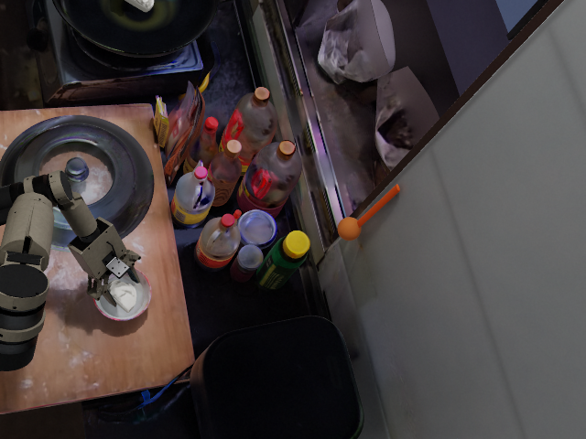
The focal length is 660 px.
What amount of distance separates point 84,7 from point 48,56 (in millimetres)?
143

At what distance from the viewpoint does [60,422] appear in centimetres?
203.6

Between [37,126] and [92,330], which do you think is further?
[37,126]

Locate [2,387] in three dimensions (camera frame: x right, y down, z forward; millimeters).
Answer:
(-568, 328, 1293)

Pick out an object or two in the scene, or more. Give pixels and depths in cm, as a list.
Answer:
- small yellow spice carton (160, 118): 148.8 cm
- bag (362, 26): 152.1 cm
- translucent bottle (195, 208): 141.6 cm

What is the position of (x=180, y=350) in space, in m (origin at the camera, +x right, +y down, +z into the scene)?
(-0.239, 0.280, 1.409)

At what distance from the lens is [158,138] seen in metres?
1.569

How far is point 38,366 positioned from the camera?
132.4 centimetres

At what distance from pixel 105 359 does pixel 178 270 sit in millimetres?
245

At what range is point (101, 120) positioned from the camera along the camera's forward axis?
1.552 meters

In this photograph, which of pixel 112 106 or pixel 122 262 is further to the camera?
pixel 112 106

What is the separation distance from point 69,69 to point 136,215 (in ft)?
1.199

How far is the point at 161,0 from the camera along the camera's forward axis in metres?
1.565

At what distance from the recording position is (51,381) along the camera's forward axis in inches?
51.98

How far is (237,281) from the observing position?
1.519 meters

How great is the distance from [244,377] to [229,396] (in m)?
0.045

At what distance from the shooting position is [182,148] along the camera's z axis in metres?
1.421

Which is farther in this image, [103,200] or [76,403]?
[76,403]
